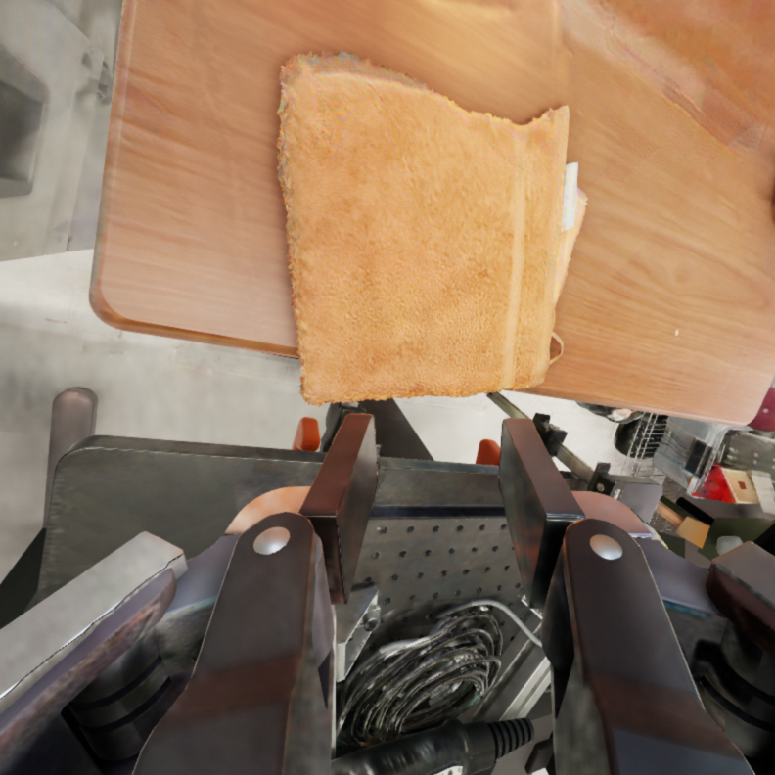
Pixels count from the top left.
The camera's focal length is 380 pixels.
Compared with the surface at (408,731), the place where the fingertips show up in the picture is higher.
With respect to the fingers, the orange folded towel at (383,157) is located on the left.
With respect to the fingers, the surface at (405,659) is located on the left.
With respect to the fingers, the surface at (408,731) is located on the left.
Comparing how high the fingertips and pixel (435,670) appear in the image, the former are higher.
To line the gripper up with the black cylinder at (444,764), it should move 0.9 cm right and 39.9 cm down.
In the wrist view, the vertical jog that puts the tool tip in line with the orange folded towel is 9.2 cm up.
